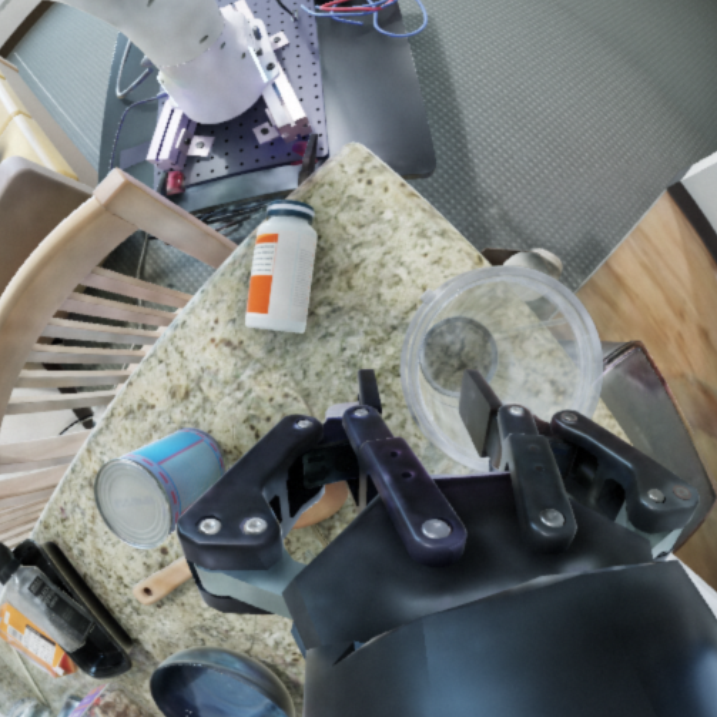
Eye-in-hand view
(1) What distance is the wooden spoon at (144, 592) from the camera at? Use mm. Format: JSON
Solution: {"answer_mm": 362}
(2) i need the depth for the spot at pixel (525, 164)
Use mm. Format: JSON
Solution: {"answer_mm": 1224}
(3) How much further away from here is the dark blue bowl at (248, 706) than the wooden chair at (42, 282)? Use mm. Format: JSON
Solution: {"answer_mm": 58}
